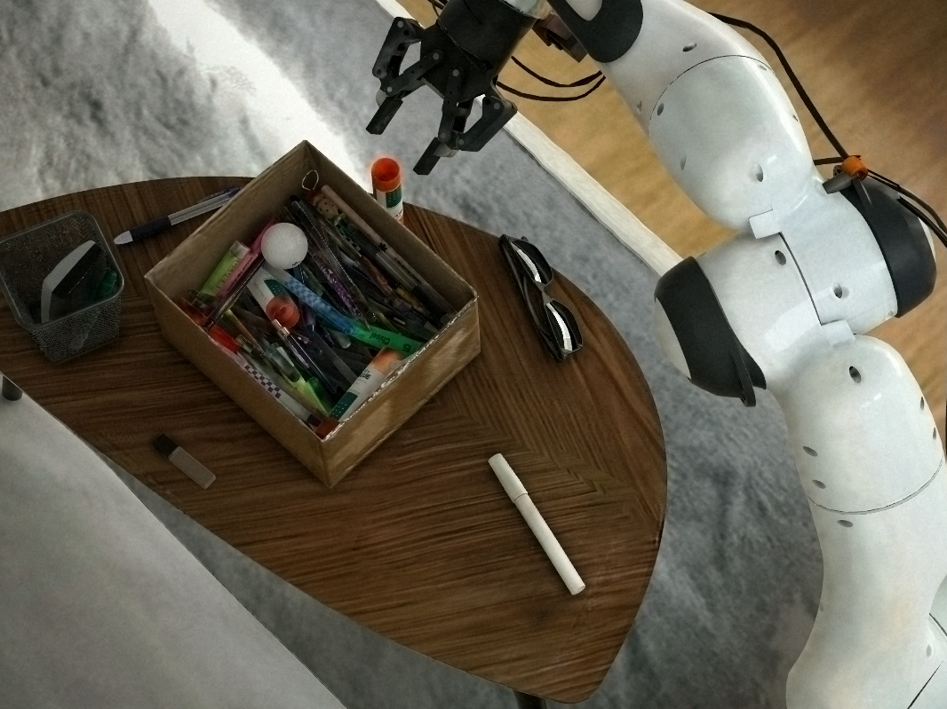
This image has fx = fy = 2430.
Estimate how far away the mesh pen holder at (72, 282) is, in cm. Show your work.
Physical size ≈ 10.0 cm
Endpoints: (12, 311), (116, 262)
Size in pixels = sqrt((116 - 12)^2 + (311 - 262)^2) = 115 px
Distance = focal length * physical size / size in pixels = 2430 * 10.0 / 115 = 211.3 cm
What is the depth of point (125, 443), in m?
2.208
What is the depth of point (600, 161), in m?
3.452
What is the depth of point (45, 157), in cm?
286.8
